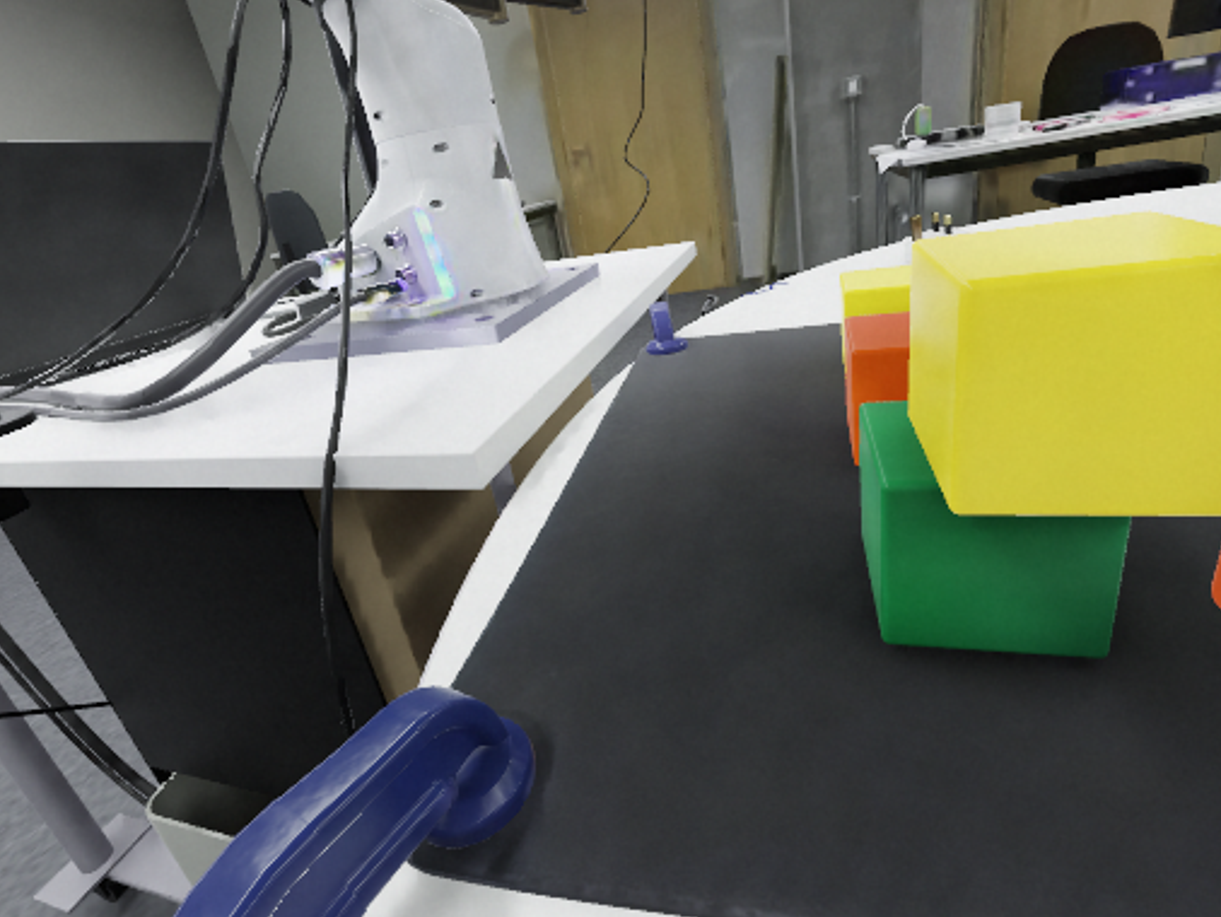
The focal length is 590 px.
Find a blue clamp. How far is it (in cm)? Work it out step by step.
Position in the image: (406, 775)
Opposite edges: (282, 794), (373, 901)
Size in the image = √((373 - 282)² + (901 - 794)²) = 140 px
Physical size ≈ 2.7 cm
Distance from the camera = focal length · physical size / size in the image = 590 · 2.7 / 140 = 11.4 cm
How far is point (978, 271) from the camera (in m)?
0.11
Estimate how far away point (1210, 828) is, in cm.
10.9
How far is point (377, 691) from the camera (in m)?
0.46
